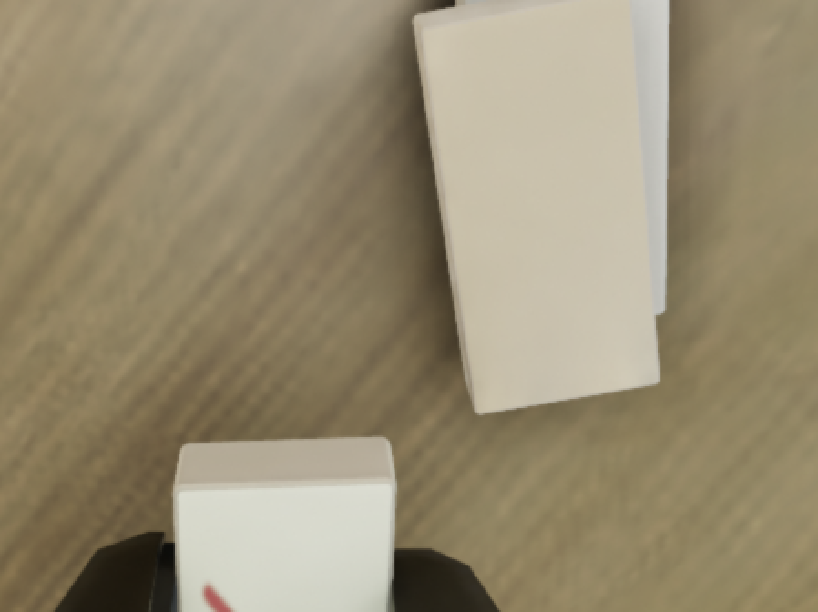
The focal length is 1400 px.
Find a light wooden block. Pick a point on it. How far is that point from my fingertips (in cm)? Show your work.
Where the fingertips would meet: at (284, 608), depth: about 20.8 cm
Light wooden block: at (578, 301), depth: about 21.2 cm
Ahead = object depth - fingertip depth = 21.2 - 20.8 = 0.4 cm
Right of the fingertips: about 4.5 cm
Down from the fingertips: about -4.6 cm
Distance = sqrt(ahead^2 + right^2 + down^2) = sqrt(0.4^2 + 4.5^2 + (-4.6)^2) = 6.4 cm
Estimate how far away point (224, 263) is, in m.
0.240
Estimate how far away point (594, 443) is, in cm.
25.5
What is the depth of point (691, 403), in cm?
25.1
